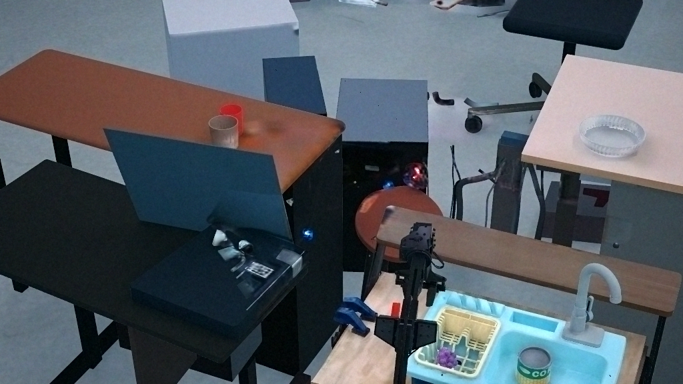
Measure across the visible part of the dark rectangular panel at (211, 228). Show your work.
Actual size ≈ 45.5 cm
Edges: (197, 142), (230, 339)
Size in the image = sqrt((230 - 197)^2 + (339 - 142)^2) = 200 px
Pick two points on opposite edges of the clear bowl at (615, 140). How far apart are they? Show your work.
Actual size ≈ 17.7 cm
Edges: (580, 136), (645, 136)
Size in the image = 645 - 580 = 65 px
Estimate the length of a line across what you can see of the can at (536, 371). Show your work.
Actual size ≈ 6.4 cm
Edges: (516, 369), (550, 374)
Size in the image = sqrt((550 - 516)^2 + (374 - 369)^2) = 34 px
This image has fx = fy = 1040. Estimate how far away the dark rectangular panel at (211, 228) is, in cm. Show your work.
Distance from the camera = focal length * actual size / size in the image = 1040 * 45.5 / 200 = 236.6 cm
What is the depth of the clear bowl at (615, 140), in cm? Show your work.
Distance from the camera = focal length * actual size / size in the image = 1040 * 17.7 / 65 = 283.2 cm
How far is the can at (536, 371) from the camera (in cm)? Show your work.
Distance from the camera = focal length * actual size / size in the image = 1040 * 6.4 / 34 = 195.8 cm
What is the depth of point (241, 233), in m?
2.56
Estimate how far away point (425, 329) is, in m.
1.75
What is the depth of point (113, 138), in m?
2.46
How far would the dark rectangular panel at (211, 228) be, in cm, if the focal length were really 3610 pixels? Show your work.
Distance from the camera = focal length * actual size / size in the image = 3610 * 45.5 / 200 = 821.3 cm
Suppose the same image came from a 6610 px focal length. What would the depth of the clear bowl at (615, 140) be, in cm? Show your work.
Distance from the camera = focal length * actual size / size in the image = 6610 * 17.7 / 65 = 1800.0 cm
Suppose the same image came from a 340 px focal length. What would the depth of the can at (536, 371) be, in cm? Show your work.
Distance from the camera = focal length * actual size / size in the image = 340 * 6.4 / 34 = 64.0 cm
